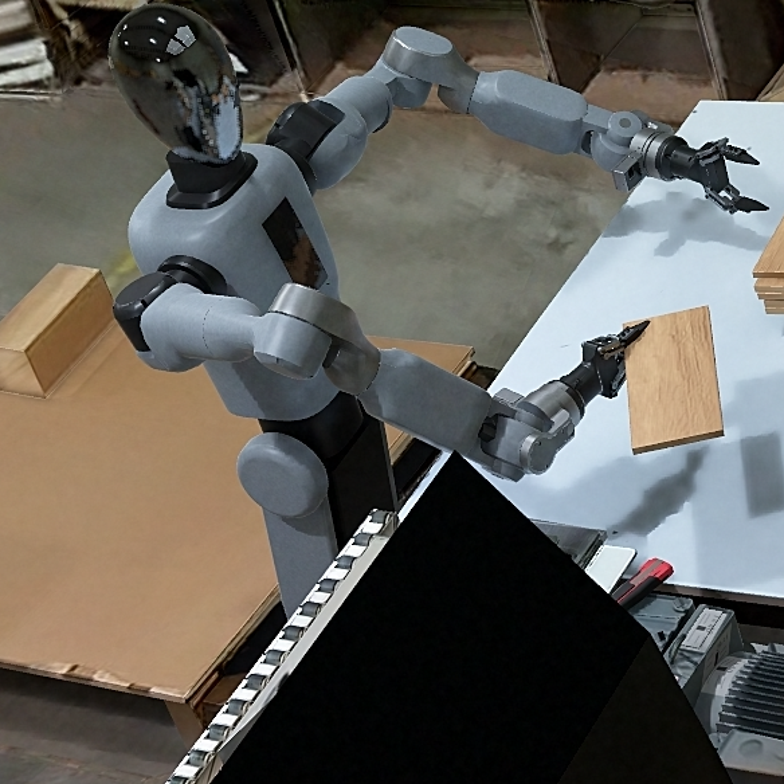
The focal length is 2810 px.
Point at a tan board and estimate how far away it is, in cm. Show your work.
Location: (666, 380)
Endpoints: (627, 385), (716, 374)
Span in pixels = sqrt((716 - 627)^2 + (385 - 374)^2) = 90 px
Physical span: about 12.7 cm
Distance from the camera = focal length * physical span / span in pixels = 2810 * 12.7 / 90 = 396.5 cm
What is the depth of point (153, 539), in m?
5.485
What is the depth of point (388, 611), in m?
2.868
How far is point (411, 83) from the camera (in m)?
4.474
